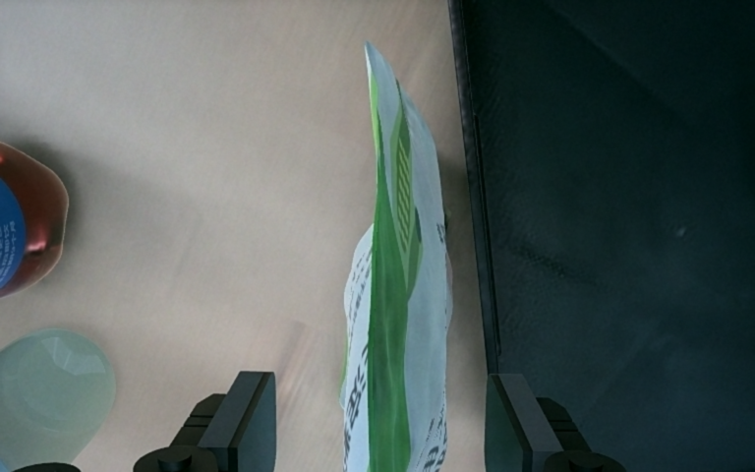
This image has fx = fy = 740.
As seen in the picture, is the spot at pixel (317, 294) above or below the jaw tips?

In the picture, the spot at pixel (317, 294) is above the jaw tips.

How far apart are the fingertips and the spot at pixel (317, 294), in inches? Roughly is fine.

The Euclidean distance from the gripper fingertips to the spot at pixel (317, 294) is 7in.

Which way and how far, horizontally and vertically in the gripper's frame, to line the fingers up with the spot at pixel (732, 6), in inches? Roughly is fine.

The alignment correction needed for the spot at pixel (732, 6) in the gripper's own frame is 6in right and 4in up.

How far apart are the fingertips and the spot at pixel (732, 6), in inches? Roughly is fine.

The Euclidean distance from the gripper fingertips to the spot at pixel (732, 6) is 10in.

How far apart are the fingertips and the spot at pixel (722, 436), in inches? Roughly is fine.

The Euclidean distance from the gripper fingertips to the spot at pixel (722, 436) is 10in.

